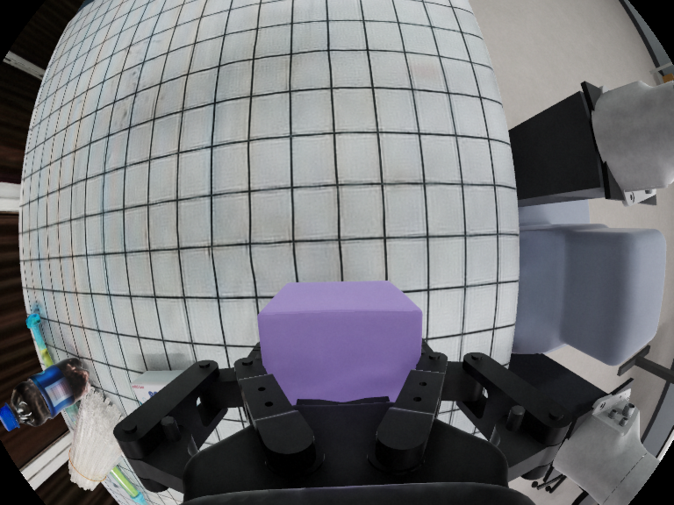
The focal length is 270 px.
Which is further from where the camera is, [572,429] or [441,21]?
[572,429]

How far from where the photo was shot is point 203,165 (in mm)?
212

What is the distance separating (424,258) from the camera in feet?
0.720

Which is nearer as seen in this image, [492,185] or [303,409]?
[303,409]

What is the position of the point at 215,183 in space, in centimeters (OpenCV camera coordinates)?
(-10.8, -6.1, 21.4)

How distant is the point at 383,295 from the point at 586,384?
55.7 cm

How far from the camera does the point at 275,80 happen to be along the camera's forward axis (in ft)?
0.679

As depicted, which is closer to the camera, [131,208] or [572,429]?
[131,208]

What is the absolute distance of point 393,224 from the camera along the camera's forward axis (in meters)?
0.217

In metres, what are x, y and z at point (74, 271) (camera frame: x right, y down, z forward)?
(-0.333, 0.024, 0.218)

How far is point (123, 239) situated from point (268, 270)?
0.557 ft

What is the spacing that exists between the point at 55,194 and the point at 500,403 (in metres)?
0.483

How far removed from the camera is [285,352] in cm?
10.6

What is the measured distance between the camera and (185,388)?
0.076 meters

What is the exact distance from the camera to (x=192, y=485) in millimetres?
37

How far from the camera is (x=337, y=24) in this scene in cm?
20.2

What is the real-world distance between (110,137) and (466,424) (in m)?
0.528
